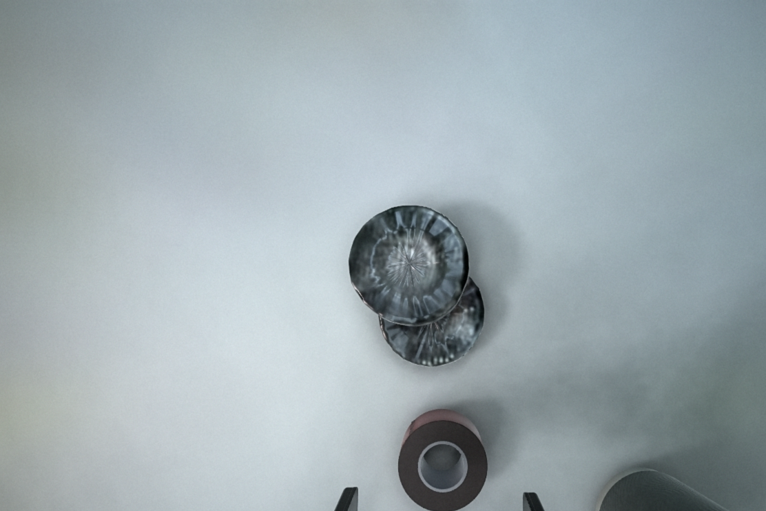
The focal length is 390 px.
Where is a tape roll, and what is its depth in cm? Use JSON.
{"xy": [433, 492], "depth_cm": 22.7}
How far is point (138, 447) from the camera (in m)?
0.26
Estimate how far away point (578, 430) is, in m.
0.26
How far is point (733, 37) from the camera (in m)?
0.27
